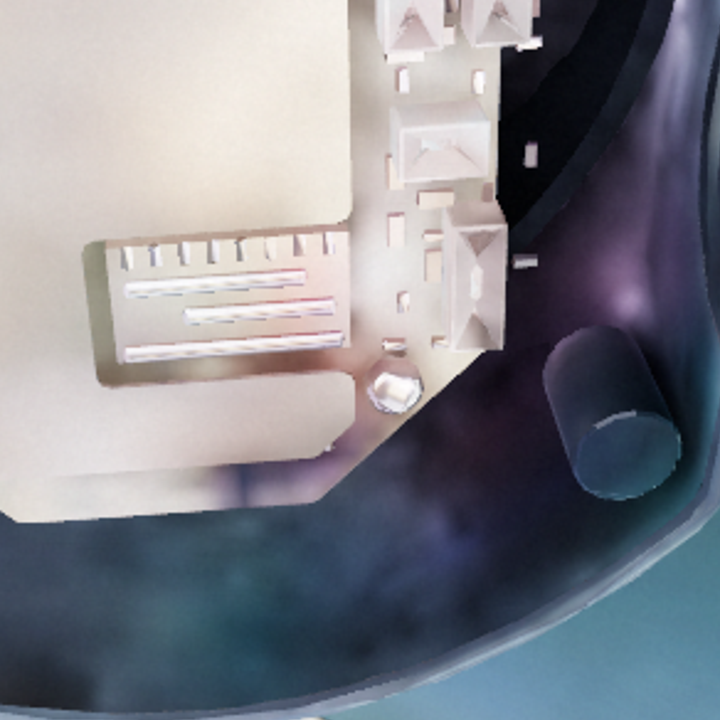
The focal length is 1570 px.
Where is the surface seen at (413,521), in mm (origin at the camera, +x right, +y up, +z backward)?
(4, -13, -129)

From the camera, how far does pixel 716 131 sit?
111 mm

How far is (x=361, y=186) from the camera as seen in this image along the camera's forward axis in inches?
4.32

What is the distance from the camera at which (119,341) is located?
0.368 ft

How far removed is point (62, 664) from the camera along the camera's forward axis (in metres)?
0.121

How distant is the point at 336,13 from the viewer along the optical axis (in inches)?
3.95

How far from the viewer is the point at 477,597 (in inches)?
4.72

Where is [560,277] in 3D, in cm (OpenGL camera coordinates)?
(1.6, 0.7, -13.0)

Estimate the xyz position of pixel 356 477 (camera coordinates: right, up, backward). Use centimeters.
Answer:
(0.0, -1.0, -13.3)

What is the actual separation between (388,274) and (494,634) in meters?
0.027

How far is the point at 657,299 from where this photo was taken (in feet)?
0.400

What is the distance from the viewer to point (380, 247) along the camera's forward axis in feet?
0.368

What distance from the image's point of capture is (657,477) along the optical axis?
11.2cm
